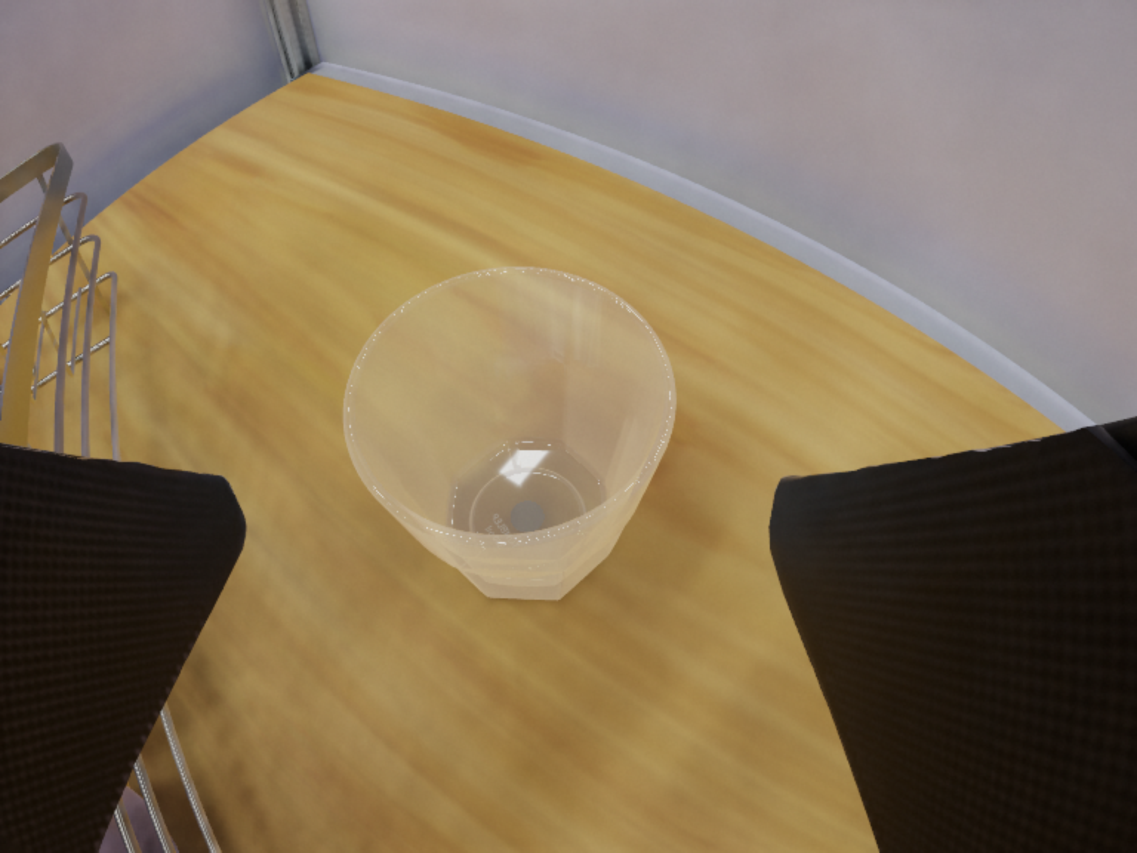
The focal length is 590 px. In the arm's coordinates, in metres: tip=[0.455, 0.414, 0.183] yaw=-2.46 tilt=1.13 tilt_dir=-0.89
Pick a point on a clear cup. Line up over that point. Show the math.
Clear cup: pixel (563, 393)
Spot straight below the gripper: (536, 640)
Gap right in the picture ≈ 0.010 m
Gap up in the picture ≈ 0.077 m
Picture right, in the arm's axes = (cos(yaw), sin(yaw)) = (cos(-2.46), sin(-2.46)) = (-0.777, -0.630)
Picture up, in the arm's axes = (-sin(yaw), cos(yaw)) = (0.630, -0.777)
Move = gap right × picture right + gap up × picture up = 0.010 × (-0.777, -0.630) + 0.077 × (0.630, -0.777) = (0.041, -0.066) m
Goal = tip + move = (0.455, 0.414) + (0.041, -0.066) = (0.496, 0.348) m
Distance to move = √(0.041² + (-0.066)²) = 0.078 m
Lined up before moving (within 0.02 m)? 0.078 ≥ 0.02, so no
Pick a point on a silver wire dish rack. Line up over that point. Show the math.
Silver wire dish rack: pixel (25, 172)
Spot straight below the gripper: (536, 640)
Gap right in the picture ≈ -0.285 m
Gap up in the picture ≈ 0.186 m
Picture right, in the arm's axes = (cos(yaw), sin(yaw)) = (cos(-2.46), sin(-2.46)) = (-0.777, -0.630)
Picture up, in the arm's axes = (-sin(yaw), cos(yaw)) = (0.630, -0.777)
Move = gap right × picture right + gap up × picture up = -0.285 × (-0.777, -0.630) + 0.186 × (0.630, -0.777) = (0.339, 0.035) m
Goal = tip + move = (0.455, 0.414) + (0.339, 0.035) = (0.794, 0.449) m
Distance to move = √(0.339² + 0.035²) = 0.341 m
Lined up before moving (within 0.02 m)? 0.341 ≥ 0.02, so no
